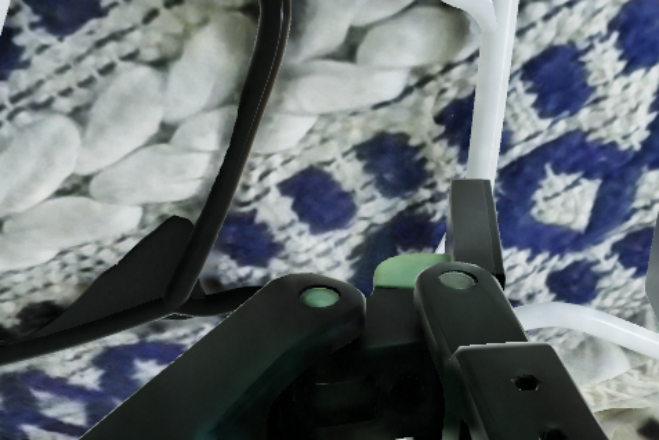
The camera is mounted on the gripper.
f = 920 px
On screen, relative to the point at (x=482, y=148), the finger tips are lower.
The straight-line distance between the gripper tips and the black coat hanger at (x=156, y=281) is 11.6 cm.
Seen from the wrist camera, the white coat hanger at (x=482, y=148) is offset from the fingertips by 1.3 cm to the left.
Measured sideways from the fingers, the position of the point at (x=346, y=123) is 4.4 cm to the left.
